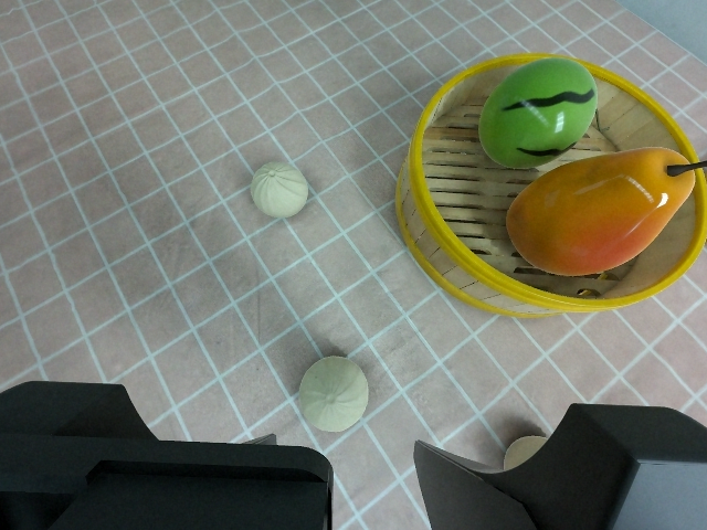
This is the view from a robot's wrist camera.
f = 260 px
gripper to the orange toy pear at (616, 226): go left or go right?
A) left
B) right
B
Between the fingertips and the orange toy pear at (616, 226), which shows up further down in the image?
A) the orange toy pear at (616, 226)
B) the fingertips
B
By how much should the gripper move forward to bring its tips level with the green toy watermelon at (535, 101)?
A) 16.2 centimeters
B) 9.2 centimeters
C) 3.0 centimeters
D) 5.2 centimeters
B
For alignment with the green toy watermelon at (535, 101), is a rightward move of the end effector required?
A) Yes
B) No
A
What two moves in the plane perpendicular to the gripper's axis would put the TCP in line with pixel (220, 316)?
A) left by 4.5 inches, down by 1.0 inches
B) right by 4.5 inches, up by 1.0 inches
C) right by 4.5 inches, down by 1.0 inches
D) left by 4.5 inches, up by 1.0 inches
D
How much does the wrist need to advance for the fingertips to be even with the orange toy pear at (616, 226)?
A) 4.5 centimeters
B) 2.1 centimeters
A
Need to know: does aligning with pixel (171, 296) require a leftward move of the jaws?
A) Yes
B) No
A
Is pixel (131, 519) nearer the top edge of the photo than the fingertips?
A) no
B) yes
A
